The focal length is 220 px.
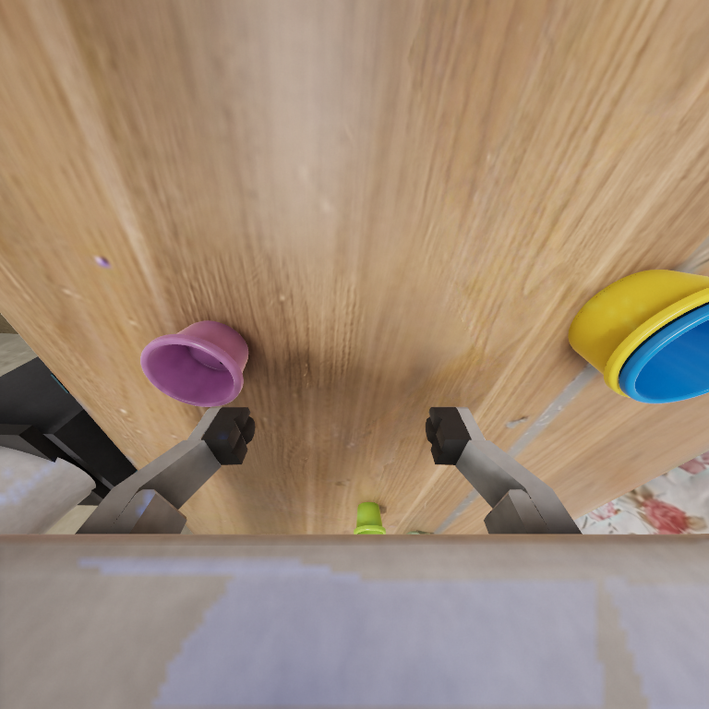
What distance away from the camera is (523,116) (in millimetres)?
103

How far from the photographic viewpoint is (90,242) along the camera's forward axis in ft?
0.42

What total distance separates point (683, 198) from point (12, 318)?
428mm

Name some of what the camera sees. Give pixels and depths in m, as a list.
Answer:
- yellow cup (614,341): 0.137 m
- purple cup (190,358): 0.173 m

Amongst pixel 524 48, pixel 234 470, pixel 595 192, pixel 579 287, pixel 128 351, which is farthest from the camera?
pixel 234 470

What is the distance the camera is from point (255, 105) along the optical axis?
3.90 inches

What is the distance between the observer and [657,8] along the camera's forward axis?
0.09 m

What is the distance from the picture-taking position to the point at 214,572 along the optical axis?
0.148 feet

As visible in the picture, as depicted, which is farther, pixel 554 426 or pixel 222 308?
pixel 554 426

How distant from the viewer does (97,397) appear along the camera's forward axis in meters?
0.20

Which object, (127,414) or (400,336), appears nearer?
(400,336)

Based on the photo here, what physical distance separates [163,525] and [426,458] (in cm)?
27.0

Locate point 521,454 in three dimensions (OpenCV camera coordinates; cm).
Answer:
(20.8, 12.5, 27.8)

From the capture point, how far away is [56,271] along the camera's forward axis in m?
0.14

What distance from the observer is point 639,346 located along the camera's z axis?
12.7cm

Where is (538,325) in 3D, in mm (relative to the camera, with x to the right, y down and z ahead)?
(139, -22, 169)

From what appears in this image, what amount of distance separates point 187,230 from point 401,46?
131 mm

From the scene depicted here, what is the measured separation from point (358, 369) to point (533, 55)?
0.18 meters
